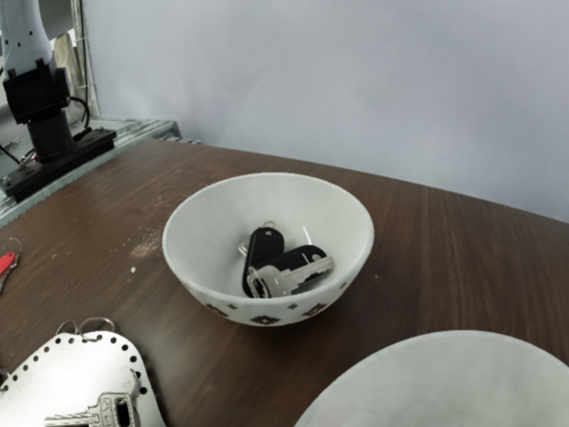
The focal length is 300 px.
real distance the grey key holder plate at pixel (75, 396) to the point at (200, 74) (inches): 18
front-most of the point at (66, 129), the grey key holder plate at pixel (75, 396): grey key holder plate at pixel (75, 396)
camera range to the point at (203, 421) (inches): 4
